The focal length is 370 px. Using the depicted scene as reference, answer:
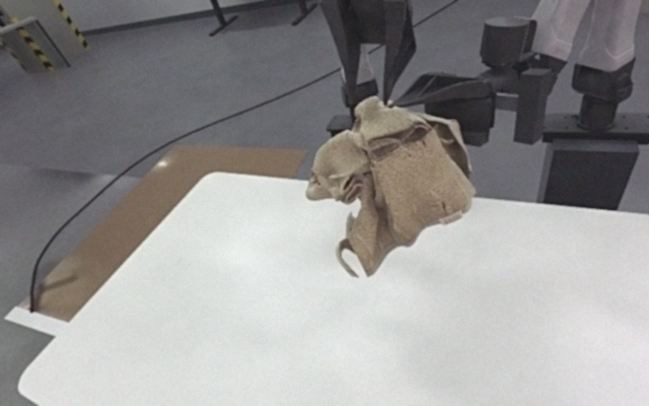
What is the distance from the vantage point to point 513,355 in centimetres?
49.4

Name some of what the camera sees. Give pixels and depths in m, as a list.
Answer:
- brown towel (432, 171): 0.433 m

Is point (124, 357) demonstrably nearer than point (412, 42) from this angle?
No

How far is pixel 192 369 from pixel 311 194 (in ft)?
1.149

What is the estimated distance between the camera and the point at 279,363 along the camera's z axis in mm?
564

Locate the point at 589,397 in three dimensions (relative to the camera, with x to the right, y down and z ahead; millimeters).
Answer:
(314, 230, 441)

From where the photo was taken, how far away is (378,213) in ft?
1.614

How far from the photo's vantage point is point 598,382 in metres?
0.449

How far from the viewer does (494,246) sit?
625mm

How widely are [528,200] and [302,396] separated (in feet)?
5.030

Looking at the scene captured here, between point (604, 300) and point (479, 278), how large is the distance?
16.3 cm

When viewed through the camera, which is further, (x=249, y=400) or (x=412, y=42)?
(x=249, y=400)

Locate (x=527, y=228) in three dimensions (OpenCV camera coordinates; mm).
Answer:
(347, 44, 634)

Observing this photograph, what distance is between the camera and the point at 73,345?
686mm

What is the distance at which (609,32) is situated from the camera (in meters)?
0.609

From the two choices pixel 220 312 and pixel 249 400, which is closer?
pixel 249 400

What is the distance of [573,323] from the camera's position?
506 mm

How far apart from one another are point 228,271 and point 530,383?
20.72 inches
